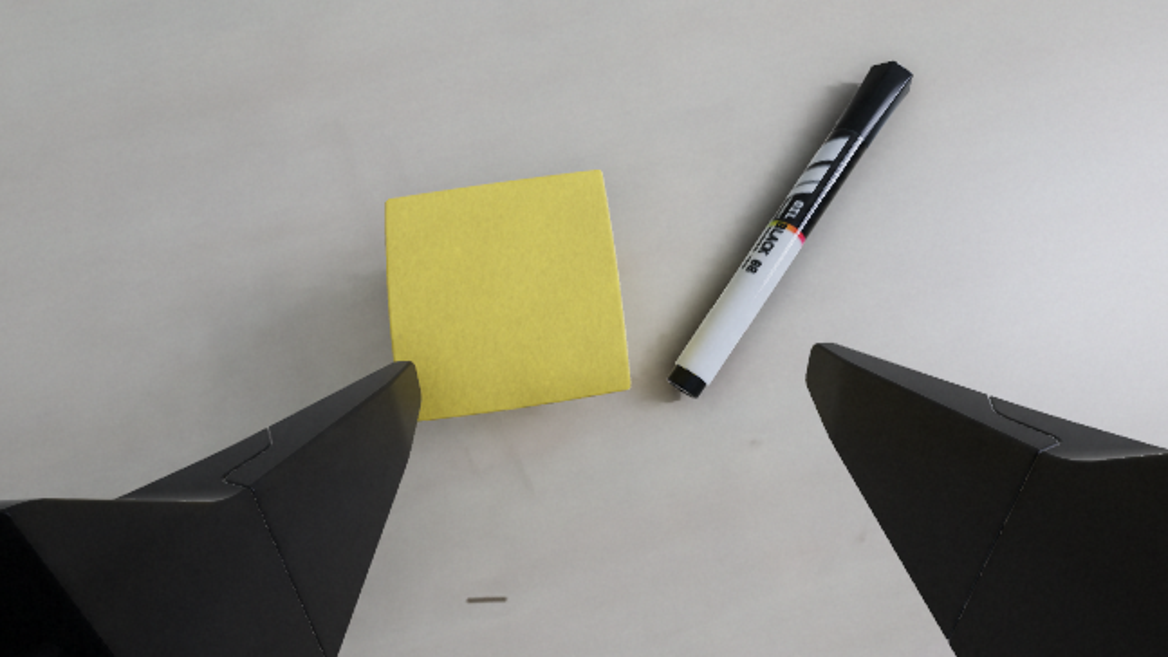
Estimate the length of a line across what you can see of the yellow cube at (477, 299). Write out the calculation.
Actual size ≈ 6.1 cm
Edge pixels: (388, 312), (618, 279)
Size in pixels = √((618 - 388)² + (312 - 279)²) = 232 px
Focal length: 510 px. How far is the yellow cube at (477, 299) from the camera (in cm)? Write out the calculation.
Distance from the camera = focal length · actual size / size in pixels = 510 · 6.1 / 232 = 13.4 cm
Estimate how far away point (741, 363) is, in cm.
19.4
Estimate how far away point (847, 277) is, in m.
0.196
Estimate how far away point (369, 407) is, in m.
0.088
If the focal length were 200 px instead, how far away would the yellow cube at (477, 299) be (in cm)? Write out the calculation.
Distance from the camera = focal length · actual size / size in pixels = 200 · 6.1 / 232 = 5.3 cm
